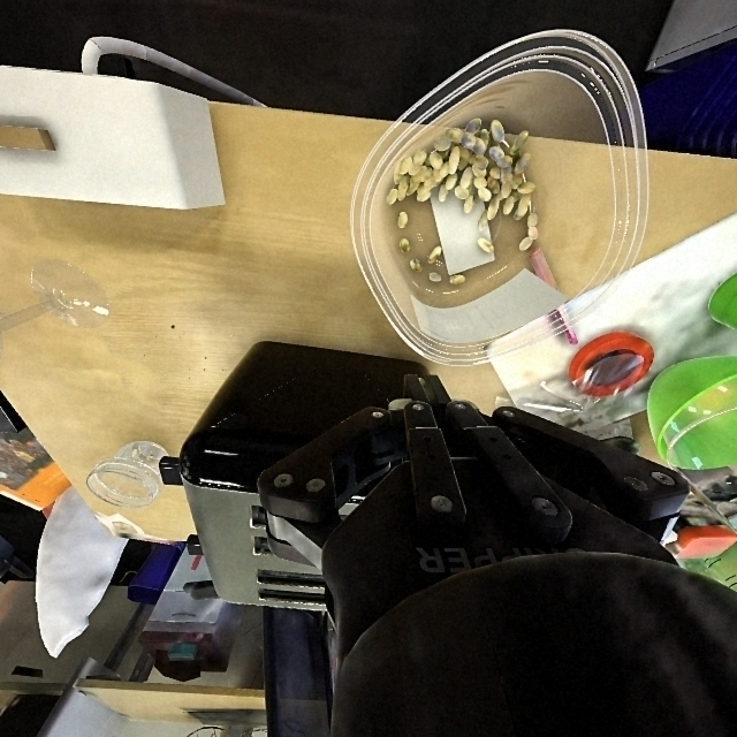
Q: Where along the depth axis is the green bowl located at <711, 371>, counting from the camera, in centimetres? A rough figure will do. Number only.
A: 31
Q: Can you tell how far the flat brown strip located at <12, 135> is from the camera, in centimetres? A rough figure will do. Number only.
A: 20
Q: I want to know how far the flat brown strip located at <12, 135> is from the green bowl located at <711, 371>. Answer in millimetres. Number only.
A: 636
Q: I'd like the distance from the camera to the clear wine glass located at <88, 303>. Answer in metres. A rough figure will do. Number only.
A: 0.33
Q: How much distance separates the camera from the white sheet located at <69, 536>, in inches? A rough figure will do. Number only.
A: 27
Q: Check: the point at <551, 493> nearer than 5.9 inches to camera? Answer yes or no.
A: yes
